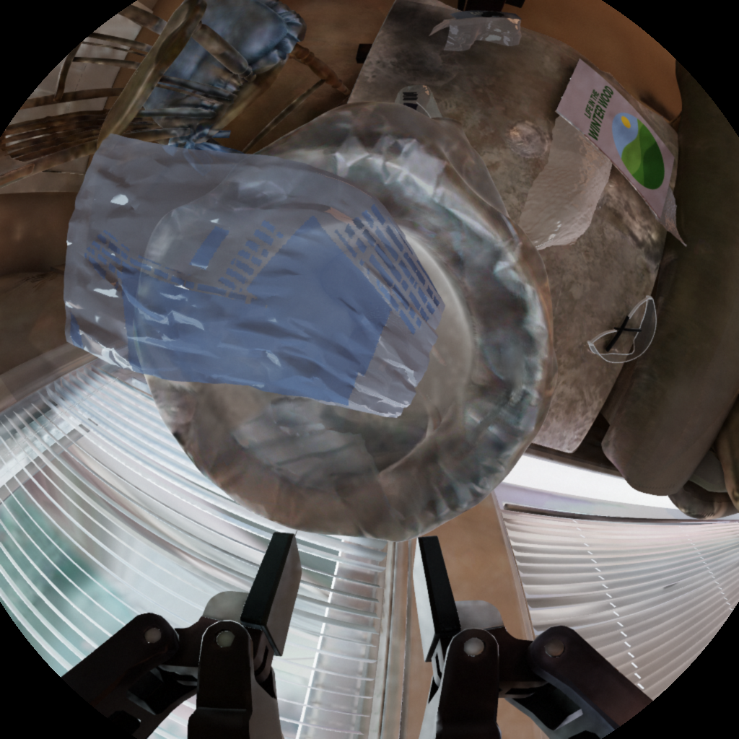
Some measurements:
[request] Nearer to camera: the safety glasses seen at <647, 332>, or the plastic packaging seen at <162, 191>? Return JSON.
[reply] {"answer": "plastic packaging"}
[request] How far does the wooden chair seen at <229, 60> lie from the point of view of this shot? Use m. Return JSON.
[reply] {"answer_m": 0.274}
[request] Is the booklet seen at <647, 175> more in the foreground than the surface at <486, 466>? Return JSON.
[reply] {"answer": false}
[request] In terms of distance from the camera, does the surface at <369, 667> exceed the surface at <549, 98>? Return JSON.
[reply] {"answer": false}
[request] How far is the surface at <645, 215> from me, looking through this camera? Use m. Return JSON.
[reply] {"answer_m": 0.279}
